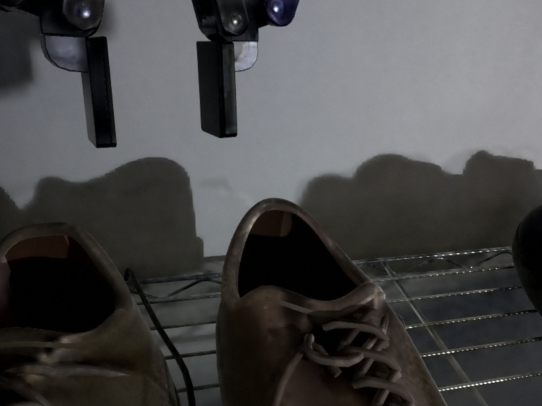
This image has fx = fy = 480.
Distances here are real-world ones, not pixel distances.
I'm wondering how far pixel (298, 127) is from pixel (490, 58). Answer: Just about 0.181 meters.
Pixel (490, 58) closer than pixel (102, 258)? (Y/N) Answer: N
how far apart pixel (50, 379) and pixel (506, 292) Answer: Around 0.507 meters, point to point.
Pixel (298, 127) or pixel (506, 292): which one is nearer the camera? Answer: Pixel (298, 127) is the nearer one.
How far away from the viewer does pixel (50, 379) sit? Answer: The camera is 0.189 meters from pixel (50, 379).
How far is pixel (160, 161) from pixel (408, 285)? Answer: My estimate is 0.288 meters.
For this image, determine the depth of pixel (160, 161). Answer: About 0.393 meters.
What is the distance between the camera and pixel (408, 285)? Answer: Roughly 0.506 meters from the viewpoint.
